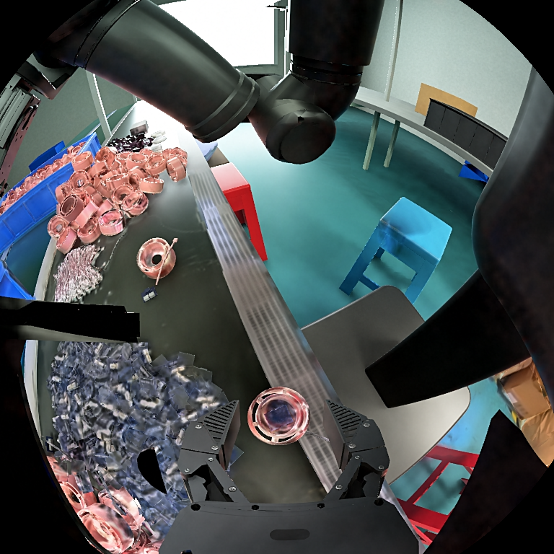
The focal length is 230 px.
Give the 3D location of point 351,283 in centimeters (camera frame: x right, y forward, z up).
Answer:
(36.0, 106.4, -3.3)

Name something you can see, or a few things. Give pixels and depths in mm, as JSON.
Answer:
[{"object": "blue stool", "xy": [415, 227], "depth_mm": 757}, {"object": "pink round housing", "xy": [154, 245], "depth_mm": 301}]

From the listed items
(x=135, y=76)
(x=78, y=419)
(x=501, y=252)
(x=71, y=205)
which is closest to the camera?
(x=501, y=252)

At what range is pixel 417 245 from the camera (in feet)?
2.33

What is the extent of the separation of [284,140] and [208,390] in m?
0.26

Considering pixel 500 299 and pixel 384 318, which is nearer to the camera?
pixel 500 299

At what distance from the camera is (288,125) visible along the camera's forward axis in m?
0.18

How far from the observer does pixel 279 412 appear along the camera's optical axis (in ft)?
0.61

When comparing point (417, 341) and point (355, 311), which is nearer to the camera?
point (417, 341)

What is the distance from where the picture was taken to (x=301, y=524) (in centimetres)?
4.5

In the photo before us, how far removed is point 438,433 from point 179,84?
910mm

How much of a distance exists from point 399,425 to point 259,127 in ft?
2.45

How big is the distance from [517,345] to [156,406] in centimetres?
43.1

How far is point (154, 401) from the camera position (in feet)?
0.61

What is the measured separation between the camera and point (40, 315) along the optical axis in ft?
0.04

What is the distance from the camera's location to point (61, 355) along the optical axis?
8.12 inches

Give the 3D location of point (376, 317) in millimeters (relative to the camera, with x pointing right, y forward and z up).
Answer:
(333, 706, -134)

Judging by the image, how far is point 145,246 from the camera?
299 millimetres
